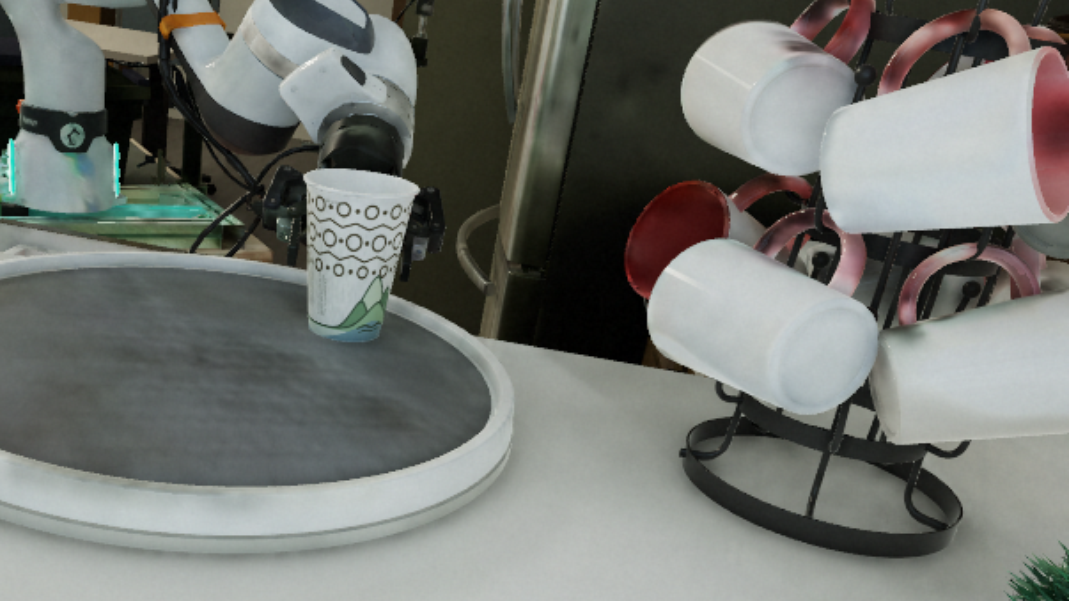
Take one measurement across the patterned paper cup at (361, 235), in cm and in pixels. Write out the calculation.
True size ~ 14.1 cm
Opposite edges: (361, 170), (361, 341)
Apparent size = 341 - 170 = 171 px
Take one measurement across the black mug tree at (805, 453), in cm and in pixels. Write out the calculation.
True size ~ 18.2 cm
Opposite edges: (689, 431), (943, 481)
Apparent size = sqrt((943 - 689)**2 + (481 - 431)**2) = 259 px
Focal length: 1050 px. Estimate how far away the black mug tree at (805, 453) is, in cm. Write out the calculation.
Distance = focal length * true size / apparent size = 1050 * 18.2 / 259 = 73.8 cm
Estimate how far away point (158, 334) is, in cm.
79.6
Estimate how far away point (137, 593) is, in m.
0.530
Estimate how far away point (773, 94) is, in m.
0.622
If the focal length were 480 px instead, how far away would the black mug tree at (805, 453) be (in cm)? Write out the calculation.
Distance = focal length * true size / apparent size = 480 * 18.2 / 259 = 33.7 cm
